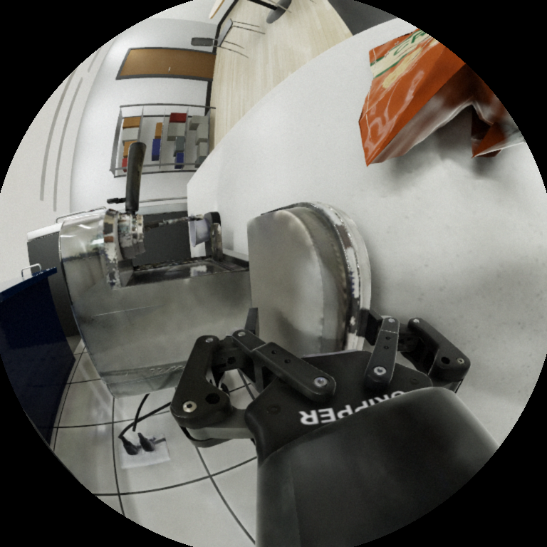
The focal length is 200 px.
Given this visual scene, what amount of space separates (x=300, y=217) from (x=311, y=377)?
0.327 ft

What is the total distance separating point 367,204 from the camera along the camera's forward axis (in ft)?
0.485

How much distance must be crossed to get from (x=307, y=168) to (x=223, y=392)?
0.218 m

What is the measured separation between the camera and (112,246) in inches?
7.11

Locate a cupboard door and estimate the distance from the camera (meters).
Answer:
[53,271], 0.351 meters

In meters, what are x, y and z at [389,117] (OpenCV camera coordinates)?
(0.062, -0.084, 0.069)

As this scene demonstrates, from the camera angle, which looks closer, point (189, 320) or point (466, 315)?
point (466, 315)

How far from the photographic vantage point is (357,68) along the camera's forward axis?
4.03 inches

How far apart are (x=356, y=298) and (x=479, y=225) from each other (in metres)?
0.103

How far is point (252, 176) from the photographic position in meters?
0.295

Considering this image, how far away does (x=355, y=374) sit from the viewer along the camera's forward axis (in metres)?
0.073

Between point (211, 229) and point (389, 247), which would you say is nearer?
point (389, 247)

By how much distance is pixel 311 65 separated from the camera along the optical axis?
0.460 feet

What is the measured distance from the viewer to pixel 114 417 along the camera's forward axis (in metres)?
0.281

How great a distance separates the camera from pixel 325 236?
0.397ft

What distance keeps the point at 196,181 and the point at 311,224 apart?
25.39 inches

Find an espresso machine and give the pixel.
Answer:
[213, 291]

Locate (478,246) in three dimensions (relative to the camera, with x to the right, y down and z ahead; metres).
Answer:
(0.135, -0.018, 0.077)

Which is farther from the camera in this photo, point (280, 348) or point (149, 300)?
point (149, 300)
